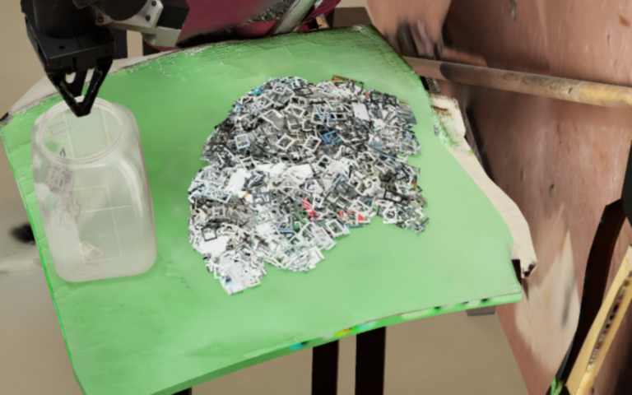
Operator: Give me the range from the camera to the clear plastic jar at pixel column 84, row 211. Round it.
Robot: Approximately 200 centimetres.
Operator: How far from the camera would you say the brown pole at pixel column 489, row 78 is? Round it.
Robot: Approximately 246 centimetres.
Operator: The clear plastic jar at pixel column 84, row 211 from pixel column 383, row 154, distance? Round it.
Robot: Approximately 38 centimetres.
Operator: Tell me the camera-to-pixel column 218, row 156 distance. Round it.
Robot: Approximately 219 centimetres.
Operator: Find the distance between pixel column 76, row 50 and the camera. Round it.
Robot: Approximately 187 centimetres.
